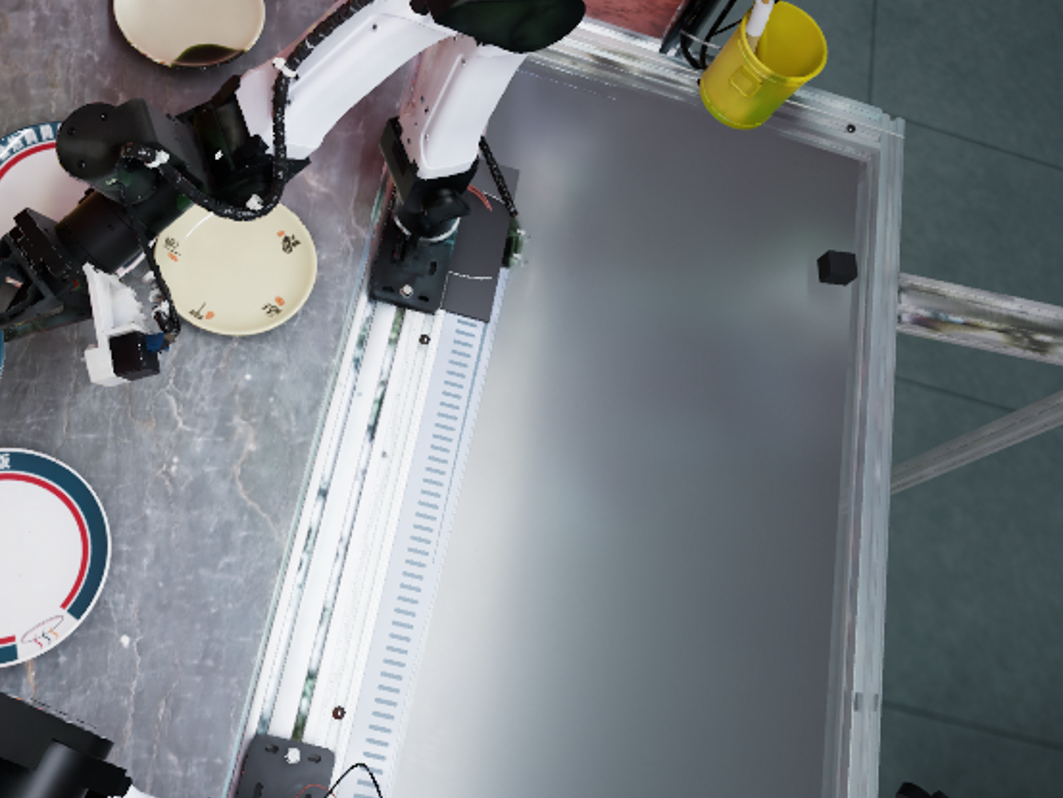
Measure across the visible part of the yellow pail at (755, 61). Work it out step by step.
Actual span ≈ 9.0 cm
Edges: (731, 36), (790, 96)
Apparent span = √((790 - 731)² + (96 - 36)²) = 84 px
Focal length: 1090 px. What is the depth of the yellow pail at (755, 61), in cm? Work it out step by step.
Depth = focal length · actual span / apparent span = 1090 · 9.0 / 84 = 116.8 cm
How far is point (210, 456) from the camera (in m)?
0.981
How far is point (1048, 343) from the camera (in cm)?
122.0
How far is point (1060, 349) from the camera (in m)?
1.221
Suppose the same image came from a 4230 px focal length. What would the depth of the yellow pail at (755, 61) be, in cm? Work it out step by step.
Depth = focal length · actual span / apparent span = 4230 · 9.0 / 84 = 453.2 cm
